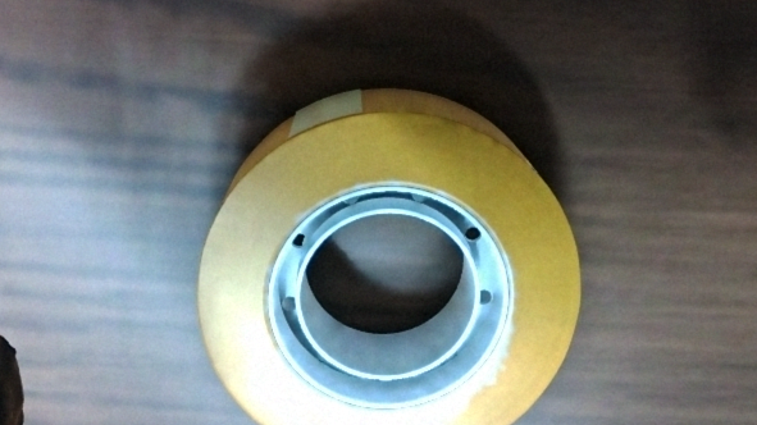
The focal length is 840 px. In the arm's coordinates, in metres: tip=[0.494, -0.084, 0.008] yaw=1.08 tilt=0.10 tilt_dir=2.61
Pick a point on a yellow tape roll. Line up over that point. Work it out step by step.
Yellow tape roll: pixel (305, 182)
Going straight down, the gripper lands at: (392, 248)
Error right in the picture ≈ -0.013 m
Error up in the picture ≈ 0.018 m
Picture right, in the arm's axes = (cos(yaw), sin(yaw)) = (cos(1.08), sin(1.08)) = (0.471, 0.882)
Picture up, in the arm's axes = (-sin(yaw), cos(yaw)) = (-0.882, 0.471)
Move = error right × picture right + error up × picture up = -0.013 × (0.471, 0.882) + 0.018 × (-0.882, 0.471) = (-0.022, -0.003) m
New position = tip + move = (0.494, -0.084) + (-0.022, -0.003) = (0.472, -0.087) m
Distance to move = √((-0.022)² + (-0.003)²) = 0.022 m
Lined up to begin with (within 0.02 m)? 0.022 ≥ 0.02, so no
